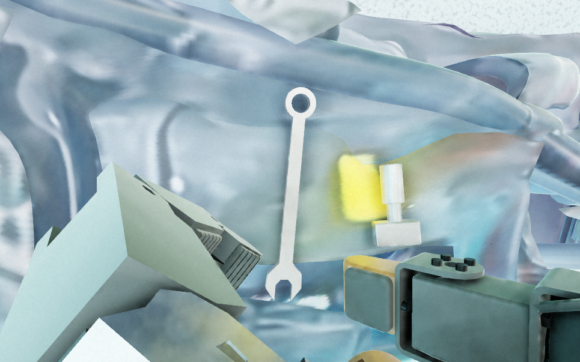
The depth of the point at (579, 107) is 0.236 m.
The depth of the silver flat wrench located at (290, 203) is 0.165 m.
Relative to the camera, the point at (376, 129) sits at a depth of 0.177 m.
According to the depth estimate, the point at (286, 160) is 0.172 m from the camera.
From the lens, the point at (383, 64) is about 0.160 m away.
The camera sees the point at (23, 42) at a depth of 0.124 m.
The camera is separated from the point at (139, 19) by 0.131 m.
